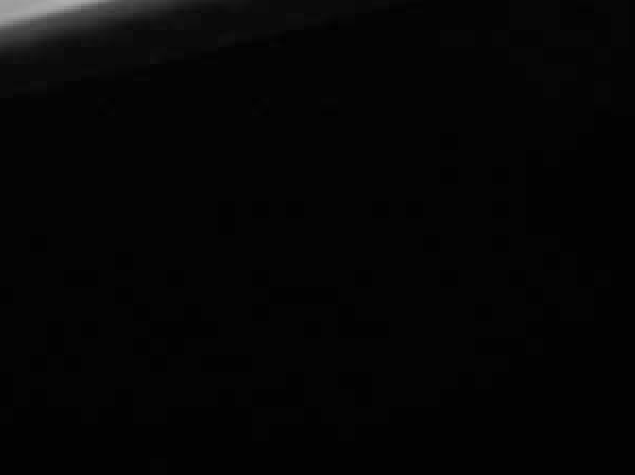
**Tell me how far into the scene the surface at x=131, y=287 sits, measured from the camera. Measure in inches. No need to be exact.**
21

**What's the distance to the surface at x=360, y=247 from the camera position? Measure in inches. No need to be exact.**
21

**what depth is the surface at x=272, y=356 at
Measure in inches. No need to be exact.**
22

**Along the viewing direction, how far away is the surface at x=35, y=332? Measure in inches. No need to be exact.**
22

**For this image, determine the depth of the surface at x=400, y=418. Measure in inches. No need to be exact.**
23

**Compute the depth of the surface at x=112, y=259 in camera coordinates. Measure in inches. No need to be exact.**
21

